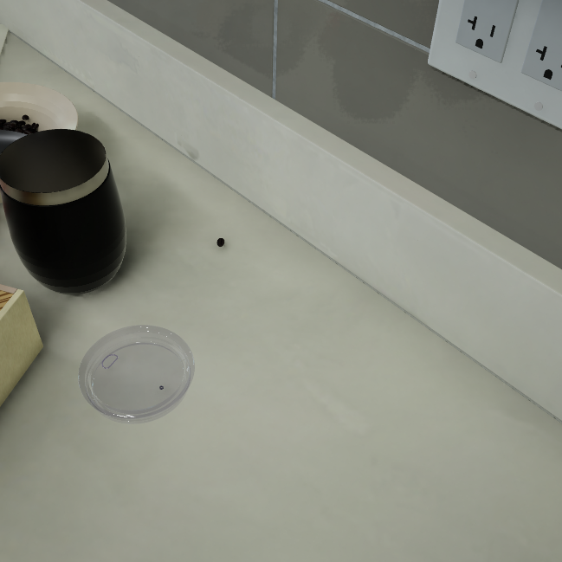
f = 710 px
Where along the depth axis is the black cup at (35, 184), counting from the camera? (in cm)
56.4 cm.

Is the camera closer to the spot at (278, 254) than to the clear lid at (160, 365)?
No.

From the camera, how far is the spot at (146, 160)? (in cm)
69.8 cm.

What is the distance between the camera and the spot at (545, 165)? (in cm)
42.9 cm.

